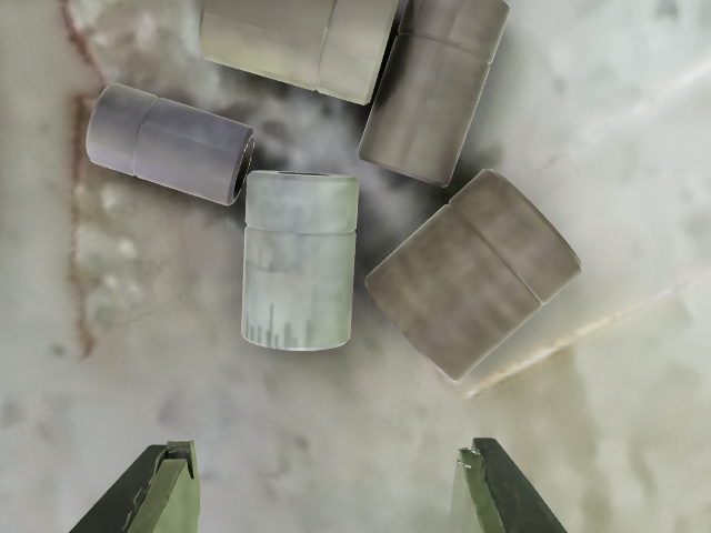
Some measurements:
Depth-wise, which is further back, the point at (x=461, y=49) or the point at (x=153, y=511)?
point at (x=461, y=49)
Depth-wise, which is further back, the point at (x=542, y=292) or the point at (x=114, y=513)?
point at (x=542, y=292)
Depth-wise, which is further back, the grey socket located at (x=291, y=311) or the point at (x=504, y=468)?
grey socket located at (x=291, y=311)
